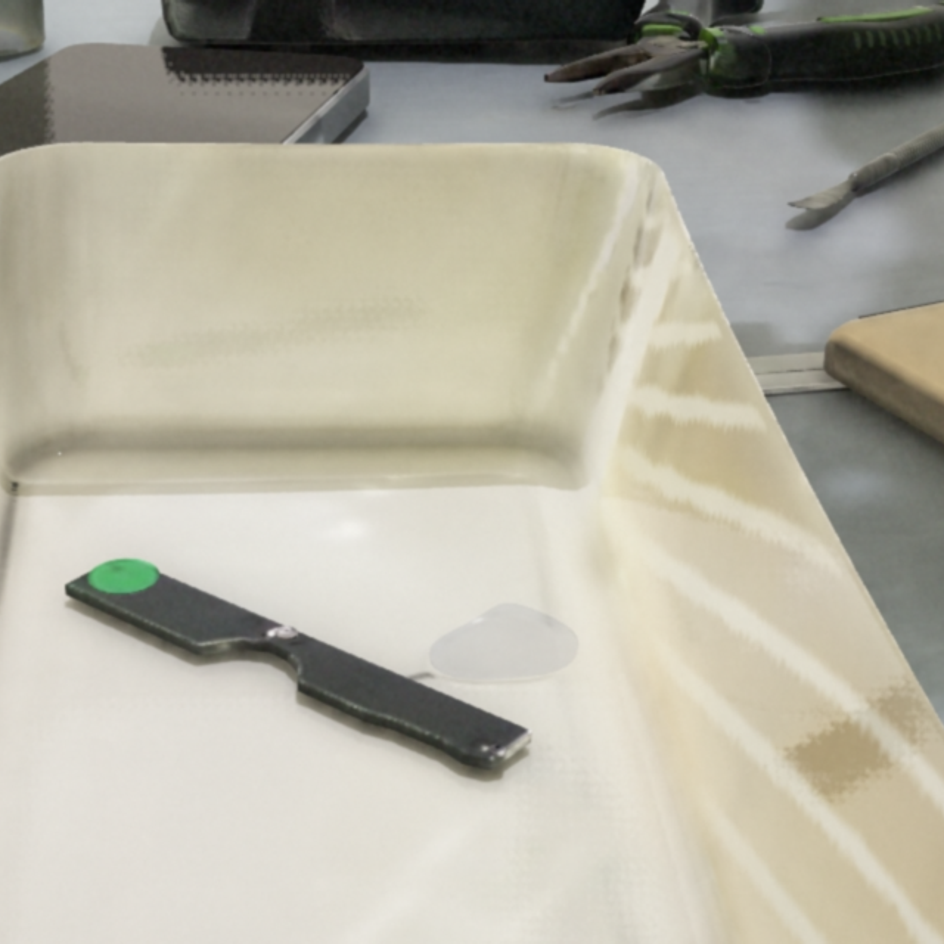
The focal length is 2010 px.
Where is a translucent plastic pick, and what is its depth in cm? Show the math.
Pixel: (497, 642)
Endpoints: (436, 641), (577, 641)
Span in pixels = 577 - 436 = 141 px
True span ≈ 1.7 cm
Distance from the camera = focal length * true span / span in pixels = 2010 * 1.7 / 141 = 24.2 cm
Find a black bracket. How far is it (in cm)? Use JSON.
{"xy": [132, 590], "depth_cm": 24.5}
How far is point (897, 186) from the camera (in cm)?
42.9
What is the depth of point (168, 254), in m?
0.275
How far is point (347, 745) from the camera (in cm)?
22.3
